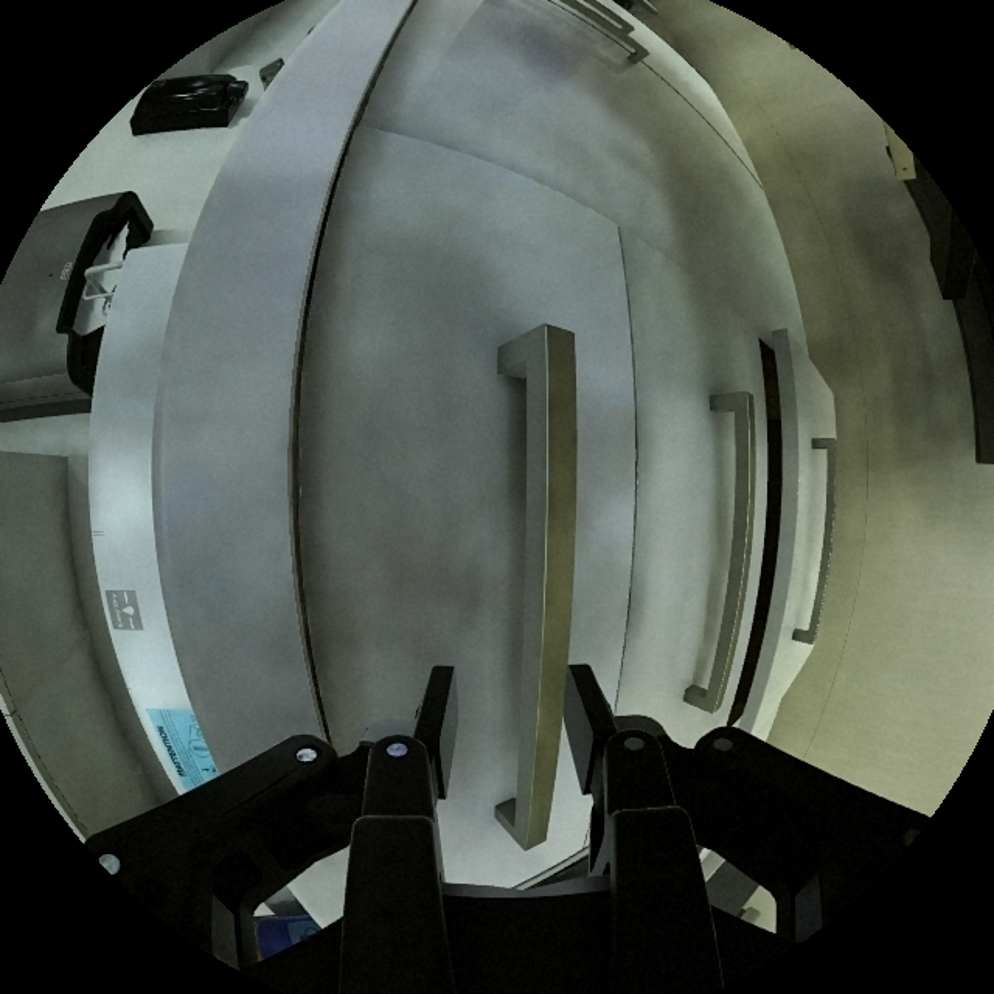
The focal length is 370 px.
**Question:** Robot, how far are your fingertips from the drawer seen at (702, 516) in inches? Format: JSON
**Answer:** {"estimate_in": 7.4}

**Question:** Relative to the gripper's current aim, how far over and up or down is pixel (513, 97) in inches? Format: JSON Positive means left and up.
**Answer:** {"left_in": -0.3, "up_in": 12.4}

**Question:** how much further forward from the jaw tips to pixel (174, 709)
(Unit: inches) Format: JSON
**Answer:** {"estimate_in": 2.7}

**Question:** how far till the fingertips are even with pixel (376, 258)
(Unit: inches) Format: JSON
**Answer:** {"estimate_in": 0.5}

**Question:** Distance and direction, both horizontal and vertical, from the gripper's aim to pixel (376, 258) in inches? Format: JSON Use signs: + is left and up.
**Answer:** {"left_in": 1.9, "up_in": 5.8}

